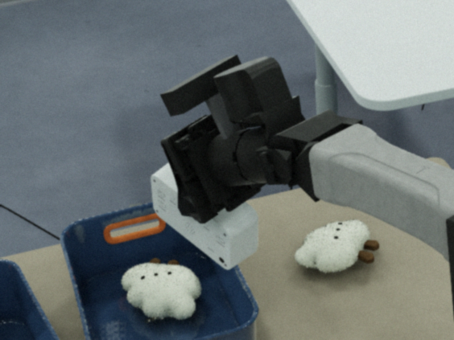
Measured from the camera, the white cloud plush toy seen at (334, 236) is 5 feet away.
